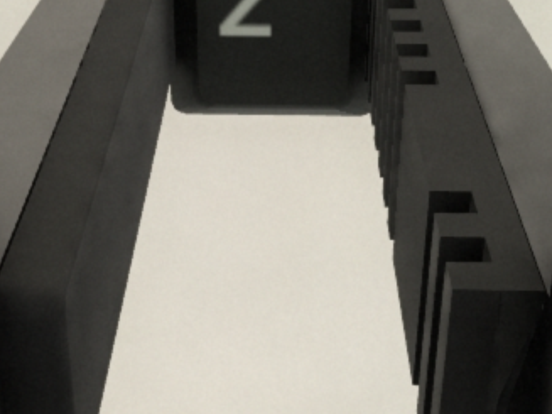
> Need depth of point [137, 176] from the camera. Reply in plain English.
Judging by eye, point [137, 176] is 70 mm from the camera.
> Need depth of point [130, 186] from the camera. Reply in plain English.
Judging by eye, point [130, 186] is 67 mm from the camera.
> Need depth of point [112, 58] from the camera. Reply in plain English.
Judging by eye, point [112, 58] is 67 mm from the camera.
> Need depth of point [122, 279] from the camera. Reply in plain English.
Judging by eye, point [122, 279] is 64 mm from the camera.
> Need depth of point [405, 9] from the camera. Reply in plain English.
Judging by eye, point [405, 9] is 73 mm from the camera.
